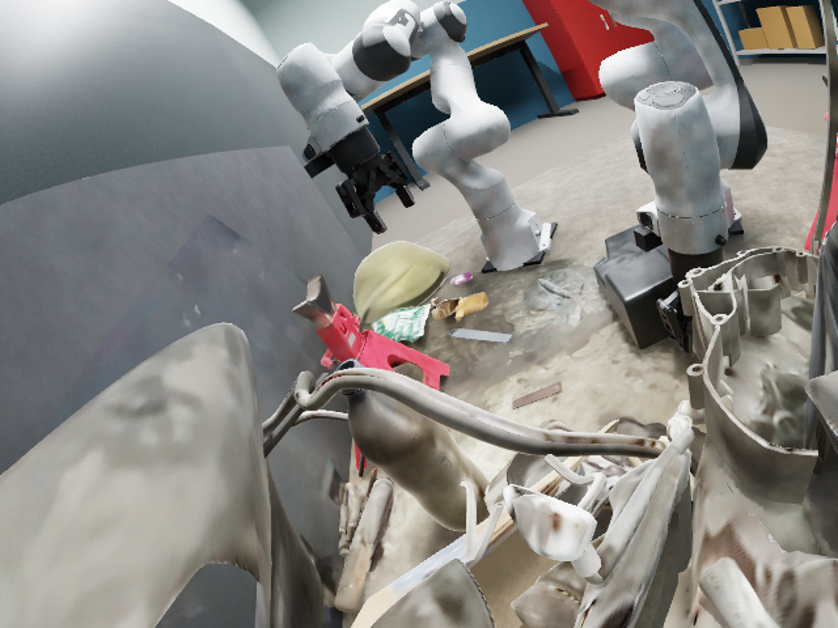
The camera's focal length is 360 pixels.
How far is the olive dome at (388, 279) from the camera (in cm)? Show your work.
Physical span: about 29.7 cm
Edges: (353, 294), (445, 257)
Span in pixels = sqrt((445 - 353)^2 + (294 - 257)^2) = 99 px
Distance from the camera = focal length * physical span / span in pixels = 360 * 29.7 / 99 = 108.0 cm
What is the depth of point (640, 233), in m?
0.40
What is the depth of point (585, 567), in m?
0.10
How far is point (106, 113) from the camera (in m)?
0.36
